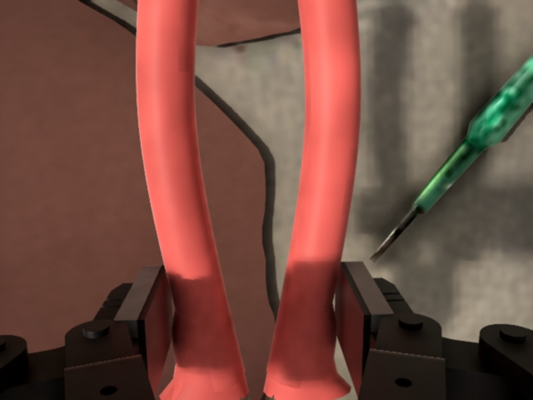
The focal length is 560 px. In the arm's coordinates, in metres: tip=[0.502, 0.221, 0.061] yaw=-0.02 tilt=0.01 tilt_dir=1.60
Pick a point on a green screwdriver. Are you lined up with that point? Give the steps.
Green screwdriver: pixel (497, 107)
Going straight down, the gripper lands at: (251, 212)
Gap right in the picture: about 0.108 m
Gap up in the picture: about 0.045 m
Picture right, in the arm's axes = (cos(yaw), sin(yaw)) = (cos(-0.02), sin(-0.02)) = (1.000, -0.020)
Picture up, in the arm's axes = (-sin(yaw), cos(yaw)) = (0.020, 1.000)
Move = gap right * picture right + gap up * picture up = 0.108 * (1.000, -0.020) + 0.045 * (0.020, 1.000) = (0.109, 0.043) m
Target = tip + move = (0.502, 0.221) + (0.109, 0.043) = (0.611, 0.264) m
Distance to move = sqrt(0.109^2 + 0.043^2) = 0.117 m
Lined up (within 0.02 m)? 0.117 >= 0.02, so no
